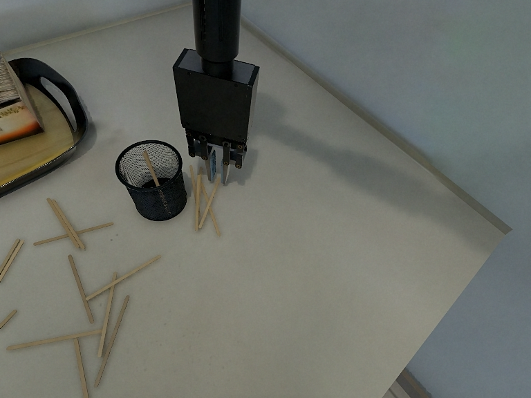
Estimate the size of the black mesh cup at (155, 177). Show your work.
True span ≈ 12.9 cm
Opposite edges: (135, 143), (178, 214)
Span in the image = √((178 − 135)² + (214 − 143)²) = 83 px
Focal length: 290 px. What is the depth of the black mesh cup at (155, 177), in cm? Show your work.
Depth = focal length × true span ÷ span in the image = 290 × 12.9 ÷ 83 = 45.1 cm
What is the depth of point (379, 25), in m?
0.540
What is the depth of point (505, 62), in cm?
43.0
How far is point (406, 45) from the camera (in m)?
0.523
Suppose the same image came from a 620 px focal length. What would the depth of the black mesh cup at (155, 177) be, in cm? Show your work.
Depth = focal length × true span ÷ span in the image = 620 × 12.9 ÷ 83 = 96.4 cm
